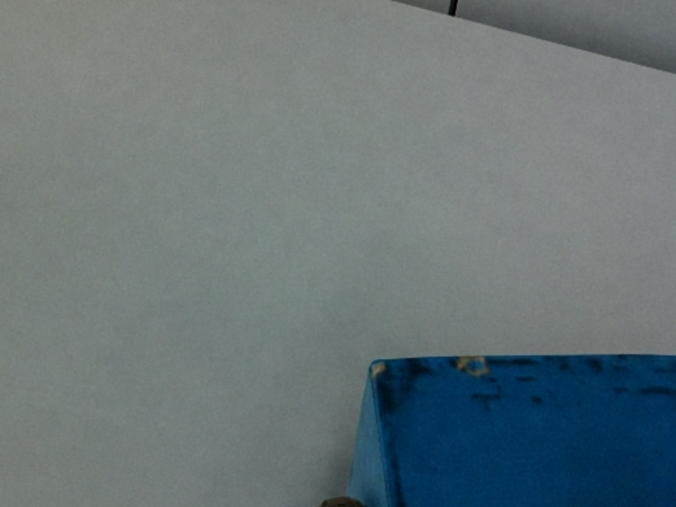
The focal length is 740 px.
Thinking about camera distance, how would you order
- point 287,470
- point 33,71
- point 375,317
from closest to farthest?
1. point 287,470
2. point 375,317
3. point 33,71

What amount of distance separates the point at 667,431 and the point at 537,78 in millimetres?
190

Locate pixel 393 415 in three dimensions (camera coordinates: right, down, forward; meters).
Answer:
(0.008, 0.022, 0.103)

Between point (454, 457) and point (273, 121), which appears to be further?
point (273, 121)

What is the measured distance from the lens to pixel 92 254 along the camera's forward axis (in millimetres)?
192

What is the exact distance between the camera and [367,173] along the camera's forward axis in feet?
0.741

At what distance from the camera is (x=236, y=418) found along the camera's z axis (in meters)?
0.161

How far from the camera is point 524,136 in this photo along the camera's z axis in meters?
0.245

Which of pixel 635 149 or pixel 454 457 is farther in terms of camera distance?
pixel 635 149

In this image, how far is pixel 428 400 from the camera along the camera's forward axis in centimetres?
10.6

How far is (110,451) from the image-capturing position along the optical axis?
0.152m

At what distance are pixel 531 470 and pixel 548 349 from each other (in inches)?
3.45

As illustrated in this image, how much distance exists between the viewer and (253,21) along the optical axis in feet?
0.943

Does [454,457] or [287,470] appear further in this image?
[287,470]

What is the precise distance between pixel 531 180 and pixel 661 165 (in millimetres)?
44

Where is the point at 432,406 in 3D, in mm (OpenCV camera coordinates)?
(13, 21, 105)

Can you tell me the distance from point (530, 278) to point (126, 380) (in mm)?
107

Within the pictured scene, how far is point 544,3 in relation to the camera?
30.8 centimetres

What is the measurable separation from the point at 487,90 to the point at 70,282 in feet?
0.517

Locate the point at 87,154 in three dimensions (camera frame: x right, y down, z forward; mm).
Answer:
(-77, -30, 222)

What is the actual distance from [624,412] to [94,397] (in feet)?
0.359

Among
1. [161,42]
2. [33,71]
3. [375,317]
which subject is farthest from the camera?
[161,42]

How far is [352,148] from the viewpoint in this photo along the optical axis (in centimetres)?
23.4
